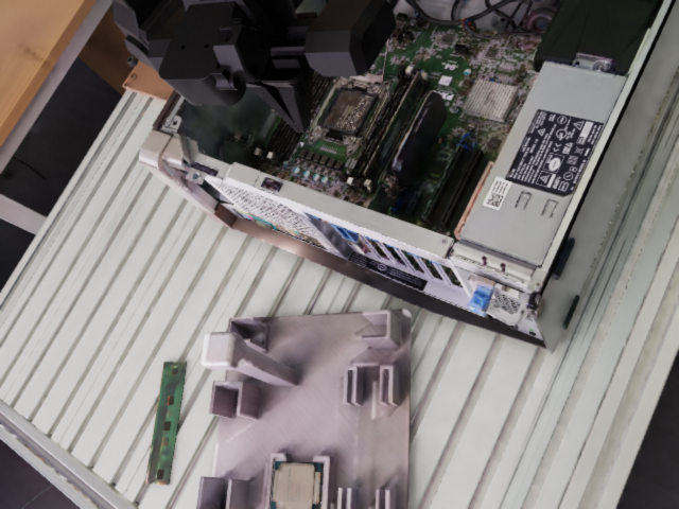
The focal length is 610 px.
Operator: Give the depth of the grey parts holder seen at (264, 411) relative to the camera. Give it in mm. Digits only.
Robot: 642
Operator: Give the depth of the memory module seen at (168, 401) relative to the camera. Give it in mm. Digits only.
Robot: 695
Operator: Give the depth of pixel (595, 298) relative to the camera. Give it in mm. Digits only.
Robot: 571
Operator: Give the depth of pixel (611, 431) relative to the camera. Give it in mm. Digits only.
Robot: 537
